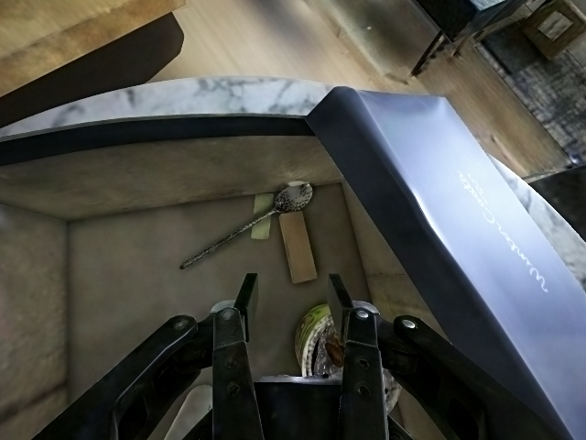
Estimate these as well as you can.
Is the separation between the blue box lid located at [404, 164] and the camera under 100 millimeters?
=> no
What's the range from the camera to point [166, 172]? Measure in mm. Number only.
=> 176
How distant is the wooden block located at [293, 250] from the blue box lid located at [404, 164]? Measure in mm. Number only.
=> 136
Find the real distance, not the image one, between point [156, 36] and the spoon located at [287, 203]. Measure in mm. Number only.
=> 306
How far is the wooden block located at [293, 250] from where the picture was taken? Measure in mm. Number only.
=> 227
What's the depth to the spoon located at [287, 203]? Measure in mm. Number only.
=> 251
